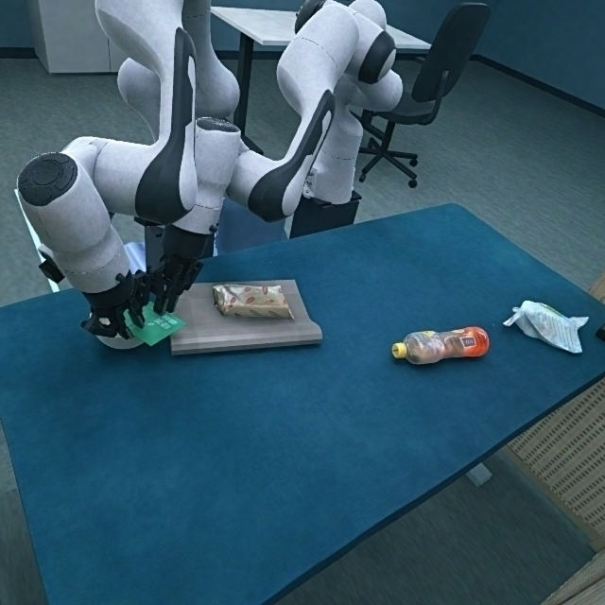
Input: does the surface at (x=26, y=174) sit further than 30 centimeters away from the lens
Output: yes
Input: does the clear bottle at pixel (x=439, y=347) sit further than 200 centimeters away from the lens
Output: no
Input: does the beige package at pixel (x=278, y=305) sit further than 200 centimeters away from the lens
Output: no
